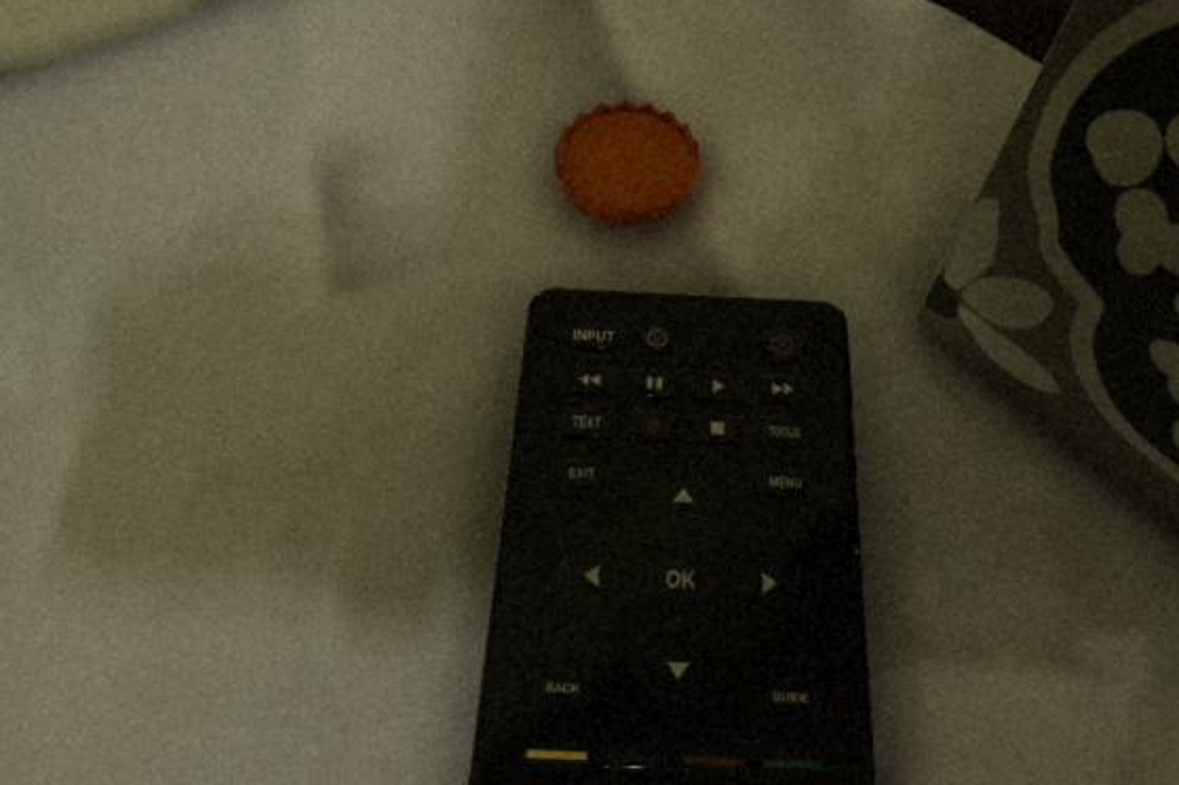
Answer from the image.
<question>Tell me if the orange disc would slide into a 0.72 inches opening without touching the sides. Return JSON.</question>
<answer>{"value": false}</answer>
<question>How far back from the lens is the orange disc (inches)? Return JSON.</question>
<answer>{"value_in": 8.1}</answer>
